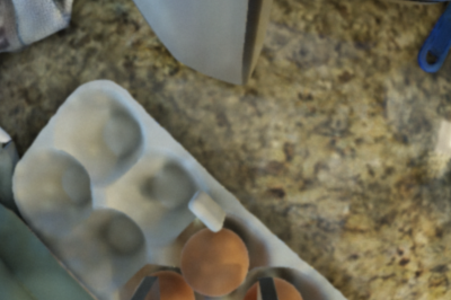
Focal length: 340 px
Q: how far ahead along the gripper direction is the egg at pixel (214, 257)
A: 0.9 cm from the fingertips.
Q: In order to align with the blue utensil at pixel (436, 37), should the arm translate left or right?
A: Right.
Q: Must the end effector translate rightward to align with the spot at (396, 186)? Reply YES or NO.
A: YES.
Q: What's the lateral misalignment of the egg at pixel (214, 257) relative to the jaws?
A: My estimate is 0.3 cm right.
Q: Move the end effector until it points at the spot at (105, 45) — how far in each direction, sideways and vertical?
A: It needs 6.9 cm left and 13.3 cm up.
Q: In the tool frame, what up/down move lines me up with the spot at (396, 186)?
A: Shift 4.3 cm up.
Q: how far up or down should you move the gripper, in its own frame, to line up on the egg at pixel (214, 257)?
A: The gripper should go 1.7 cm up.
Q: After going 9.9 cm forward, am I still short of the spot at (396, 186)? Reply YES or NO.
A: NO.
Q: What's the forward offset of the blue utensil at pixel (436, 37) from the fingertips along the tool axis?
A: Approx. 3.4 cm.
